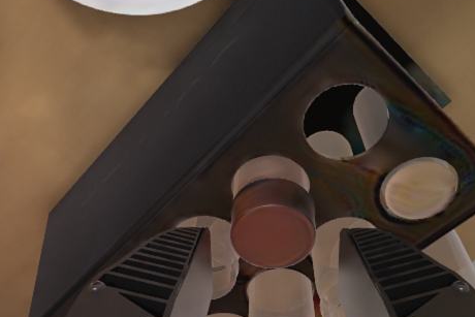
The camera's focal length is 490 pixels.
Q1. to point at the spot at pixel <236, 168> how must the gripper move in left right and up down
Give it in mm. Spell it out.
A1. fourteen millimetres left / nineteen millimetres up

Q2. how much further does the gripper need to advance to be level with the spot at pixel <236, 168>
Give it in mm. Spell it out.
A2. thirty-two millimetres

